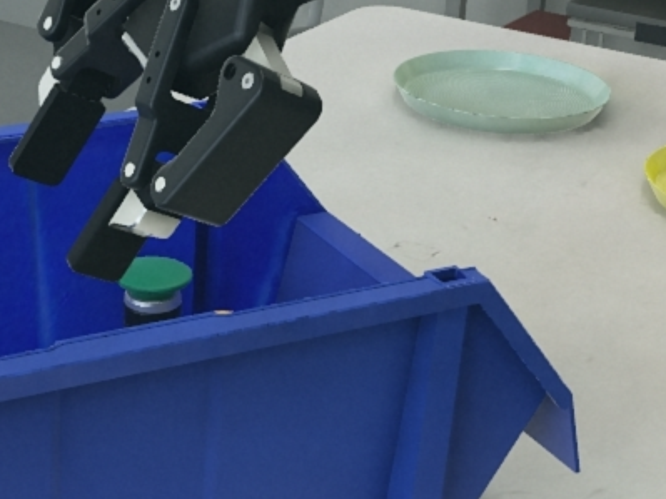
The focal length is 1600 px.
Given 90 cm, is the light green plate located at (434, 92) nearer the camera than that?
Nope

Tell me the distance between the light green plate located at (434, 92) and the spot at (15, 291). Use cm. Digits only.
65.6

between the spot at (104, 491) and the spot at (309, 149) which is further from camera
spot at (309, 149)

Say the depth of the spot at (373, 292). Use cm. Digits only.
65.4

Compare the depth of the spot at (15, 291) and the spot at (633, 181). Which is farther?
spot at (633, 181)

